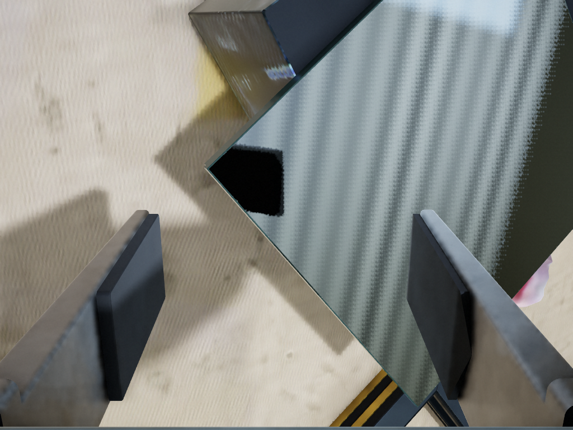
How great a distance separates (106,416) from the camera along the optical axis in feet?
0.936

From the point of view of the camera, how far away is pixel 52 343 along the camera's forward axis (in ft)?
0.343

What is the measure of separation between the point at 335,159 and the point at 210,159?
0.152 feet

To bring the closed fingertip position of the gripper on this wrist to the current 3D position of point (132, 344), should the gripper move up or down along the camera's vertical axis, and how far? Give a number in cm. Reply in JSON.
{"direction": "down", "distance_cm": 1.9}

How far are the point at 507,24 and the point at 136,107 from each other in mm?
156

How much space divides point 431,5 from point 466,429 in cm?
17.5

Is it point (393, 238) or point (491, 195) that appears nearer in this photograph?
point (393, 238)

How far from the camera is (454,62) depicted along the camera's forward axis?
8.82 inches

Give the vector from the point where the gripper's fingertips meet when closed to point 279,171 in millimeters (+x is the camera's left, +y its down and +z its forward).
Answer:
(2, -28, 22)

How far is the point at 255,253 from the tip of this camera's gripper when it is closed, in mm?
123

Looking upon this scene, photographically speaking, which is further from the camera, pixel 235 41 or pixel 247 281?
pixel 247 281

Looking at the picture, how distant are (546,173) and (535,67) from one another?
0.051 m

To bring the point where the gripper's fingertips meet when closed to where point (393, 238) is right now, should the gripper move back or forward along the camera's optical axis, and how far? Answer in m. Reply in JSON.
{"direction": "forward", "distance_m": 0.056}

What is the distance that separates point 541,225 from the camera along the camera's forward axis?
27.8cm

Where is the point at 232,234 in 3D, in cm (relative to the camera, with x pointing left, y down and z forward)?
(2.7, 1.0, 29.0)

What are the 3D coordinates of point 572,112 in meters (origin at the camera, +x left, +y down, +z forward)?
(-0.130, -0.047, 0.265)

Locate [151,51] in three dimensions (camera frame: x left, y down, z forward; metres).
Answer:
(0.057, -0.069, 0.247)

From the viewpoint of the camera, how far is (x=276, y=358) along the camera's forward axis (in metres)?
0.326

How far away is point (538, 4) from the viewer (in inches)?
9.31

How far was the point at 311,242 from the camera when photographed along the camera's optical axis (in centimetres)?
21.6

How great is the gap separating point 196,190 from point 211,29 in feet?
0.246

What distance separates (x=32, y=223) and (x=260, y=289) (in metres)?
0.118

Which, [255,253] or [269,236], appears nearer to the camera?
[269,236]

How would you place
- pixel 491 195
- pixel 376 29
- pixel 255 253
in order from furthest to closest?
1. pixel 255 253
2. pixel 491 195
3. pixel 376 29

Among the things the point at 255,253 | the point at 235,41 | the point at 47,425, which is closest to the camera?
the point at 47,425

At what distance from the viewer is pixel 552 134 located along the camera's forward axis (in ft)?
0.862

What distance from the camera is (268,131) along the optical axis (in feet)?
0.638
